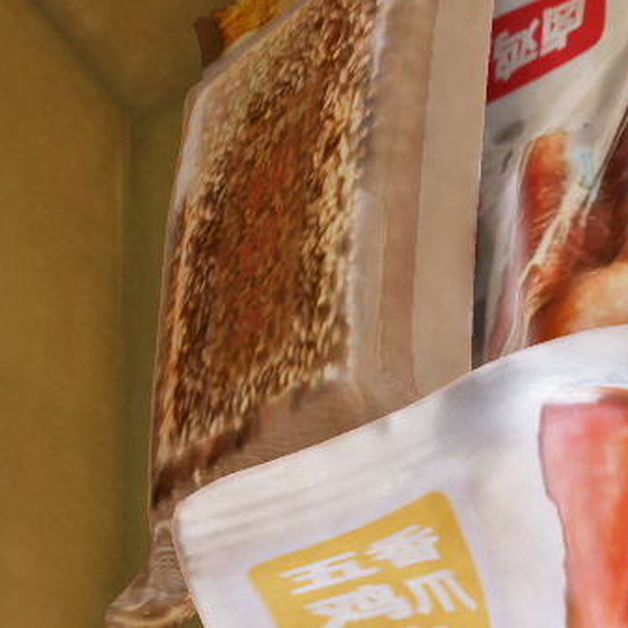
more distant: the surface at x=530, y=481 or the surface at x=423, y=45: surface at x=423, y=45
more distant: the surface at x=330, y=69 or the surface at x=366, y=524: surface at x=330, y=69
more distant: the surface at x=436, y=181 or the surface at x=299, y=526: surface at x=436, y=181
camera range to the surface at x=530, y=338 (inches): 15
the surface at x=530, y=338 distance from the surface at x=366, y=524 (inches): 2
